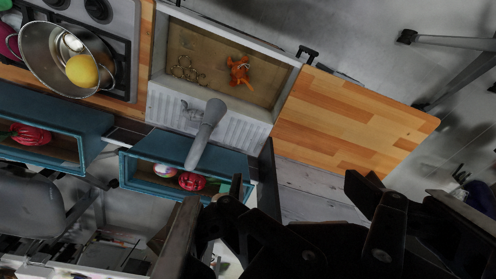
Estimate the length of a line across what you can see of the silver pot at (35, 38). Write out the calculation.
Physical size ≈ 13.5 cm
Edges: (40, 81), (91, 31)
Apparent size = √((91 − 40)² + (81 − 31)²) = 71 px
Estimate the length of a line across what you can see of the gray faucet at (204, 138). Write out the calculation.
Physical size ≈ 12.3 cm
Edges: (193, 169), (219, 99)
Apparent size = √((219 − 193)² + (169 − 99)²) = 75 px
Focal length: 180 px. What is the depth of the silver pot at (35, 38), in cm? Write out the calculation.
Distance from the camera = focal length × physical size ÷ apparent size = 180 × 13.5 ÷ 71 = 34.2 cm
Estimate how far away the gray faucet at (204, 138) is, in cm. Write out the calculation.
Distance from the camera = focal length × physical size ÷ apparent size = 180 × 12.3 ÷ 75 = 29.5 cm
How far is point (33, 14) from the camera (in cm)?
34.7
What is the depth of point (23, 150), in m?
0.359
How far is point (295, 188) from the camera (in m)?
0.443
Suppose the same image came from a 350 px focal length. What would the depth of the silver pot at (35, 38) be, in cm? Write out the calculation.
Distance from the camera = focal length × physical size ÷ apparent size = 350 × 13.5 ÷ 71 = 66.5 cm
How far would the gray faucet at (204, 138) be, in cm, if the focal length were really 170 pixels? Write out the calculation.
Distance from the camera = focal length × physical size ÷ apparent size = 170 × 12.3 ÷ 75 = 27.9 cm
